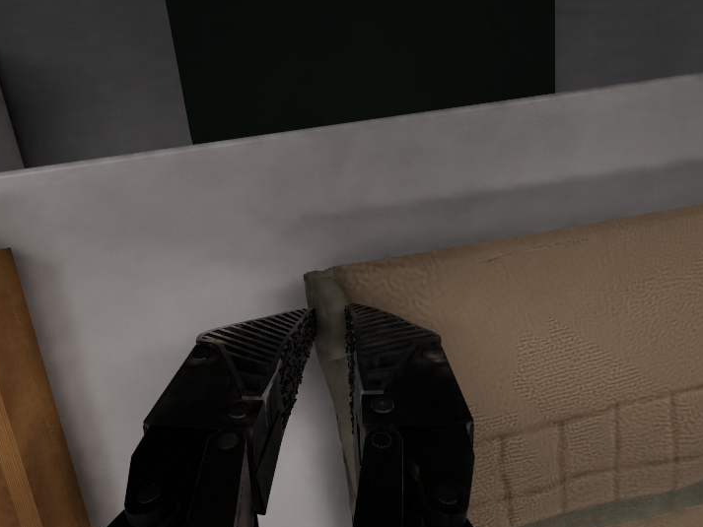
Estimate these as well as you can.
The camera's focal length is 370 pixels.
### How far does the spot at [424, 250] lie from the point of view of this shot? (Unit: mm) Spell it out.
one hundred eighty-one millimetres

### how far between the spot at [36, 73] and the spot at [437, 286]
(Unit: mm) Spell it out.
one thousand seventy-seven millimetres

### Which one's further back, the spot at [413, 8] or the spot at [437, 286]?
the spot at [413, 8]

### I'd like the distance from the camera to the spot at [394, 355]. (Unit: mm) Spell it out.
one hundred one millimetres

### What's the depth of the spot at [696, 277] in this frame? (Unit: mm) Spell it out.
one hundred seventy millimetres

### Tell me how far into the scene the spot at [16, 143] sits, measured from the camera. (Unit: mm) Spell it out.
eight hundred thirty-six millimetres

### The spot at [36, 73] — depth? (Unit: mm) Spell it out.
eight hundred twenty-six millimetres

